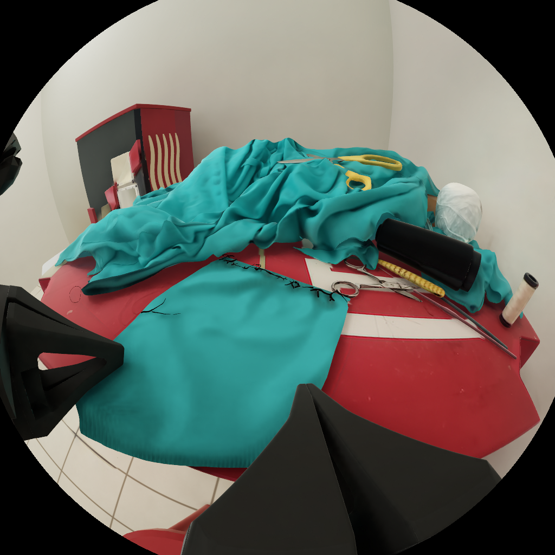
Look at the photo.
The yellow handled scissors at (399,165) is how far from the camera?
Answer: 9.4 in
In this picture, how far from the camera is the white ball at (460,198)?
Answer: 7.5 in
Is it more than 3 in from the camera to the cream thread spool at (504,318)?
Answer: yes
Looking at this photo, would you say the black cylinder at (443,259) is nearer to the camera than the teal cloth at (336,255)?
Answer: yes
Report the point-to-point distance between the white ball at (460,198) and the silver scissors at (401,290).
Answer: 7.2 in
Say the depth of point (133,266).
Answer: 7.2 in
